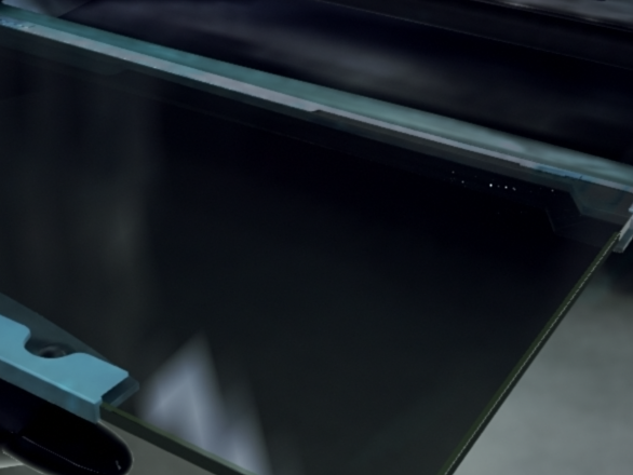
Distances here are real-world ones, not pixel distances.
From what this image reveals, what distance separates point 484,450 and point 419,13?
0.153m

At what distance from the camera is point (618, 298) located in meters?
0.280

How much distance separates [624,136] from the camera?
292 mm

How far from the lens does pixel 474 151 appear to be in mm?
267

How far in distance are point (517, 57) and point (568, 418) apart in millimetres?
142

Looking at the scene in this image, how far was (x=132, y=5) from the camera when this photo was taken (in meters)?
0.377

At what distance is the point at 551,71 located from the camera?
0.327 m

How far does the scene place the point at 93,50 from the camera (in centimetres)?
32.0

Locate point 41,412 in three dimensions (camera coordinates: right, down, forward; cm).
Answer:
(-5.1, 3.2, 18.1)

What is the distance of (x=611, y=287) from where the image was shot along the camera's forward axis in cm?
28.4

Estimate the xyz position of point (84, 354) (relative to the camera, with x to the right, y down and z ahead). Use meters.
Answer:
(-0.041, 0.021, 0.172)

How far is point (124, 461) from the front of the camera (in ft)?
0.562

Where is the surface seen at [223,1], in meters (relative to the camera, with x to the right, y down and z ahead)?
(-0.036, -0.091, 0.379)

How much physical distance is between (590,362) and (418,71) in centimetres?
11.9

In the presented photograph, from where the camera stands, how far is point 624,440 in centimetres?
23.5
